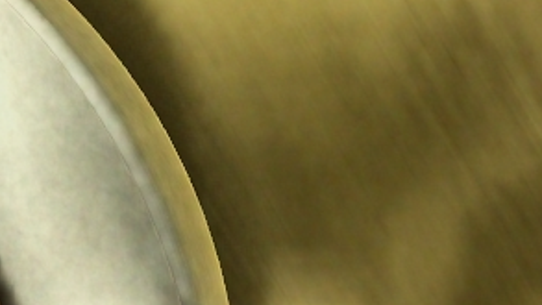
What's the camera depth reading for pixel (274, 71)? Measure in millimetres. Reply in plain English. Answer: Pixel (274, 71) sits about 187 mm away.
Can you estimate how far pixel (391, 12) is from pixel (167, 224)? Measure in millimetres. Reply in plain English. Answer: My estimate is 56 mm.
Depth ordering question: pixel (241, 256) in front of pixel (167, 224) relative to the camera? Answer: no
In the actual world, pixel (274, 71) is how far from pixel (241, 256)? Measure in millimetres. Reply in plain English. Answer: Just about 38 mm.
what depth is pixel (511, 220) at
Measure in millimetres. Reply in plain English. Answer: The camera is 180 mm from pixel (511, 220).
